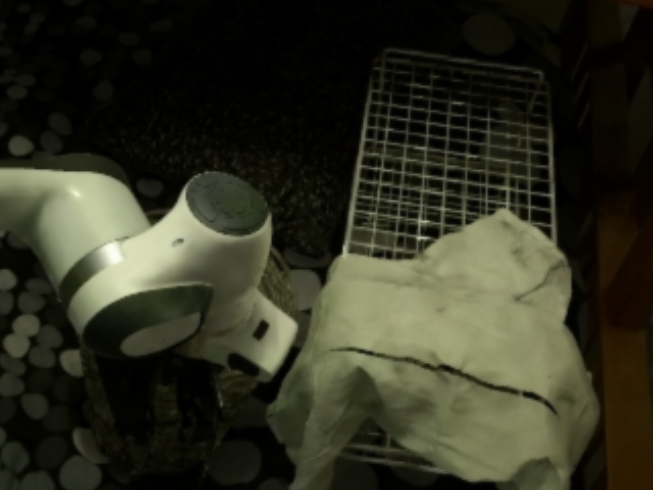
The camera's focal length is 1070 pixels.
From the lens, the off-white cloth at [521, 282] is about 4.1 feet away.
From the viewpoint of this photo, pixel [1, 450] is 4.5 feet away.
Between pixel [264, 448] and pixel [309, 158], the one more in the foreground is pixel [264, 448].
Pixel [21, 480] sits 4.5 feet from the camera.
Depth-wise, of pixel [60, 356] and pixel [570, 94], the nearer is pixel [60, 356].
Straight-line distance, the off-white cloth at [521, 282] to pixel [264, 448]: 1.4 feet.
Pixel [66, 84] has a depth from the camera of 6.2 feet.
